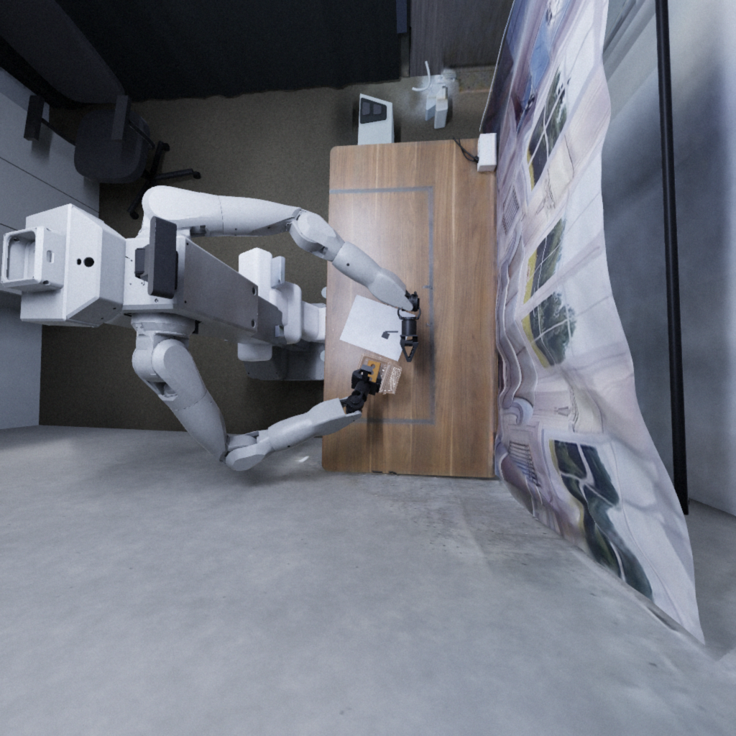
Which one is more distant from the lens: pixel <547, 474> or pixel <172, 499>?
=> pixel <172, 499>
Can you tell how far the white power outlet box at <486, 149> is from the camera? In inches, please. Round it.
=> 55 inches
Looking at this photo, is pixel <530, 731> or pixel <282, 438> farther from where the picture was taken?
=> pixel <282, 438>
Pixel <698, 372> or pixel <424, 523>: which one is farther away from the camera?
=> pixel <698, 372>
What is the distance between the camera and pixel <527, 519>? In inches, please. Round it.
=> 39 inches
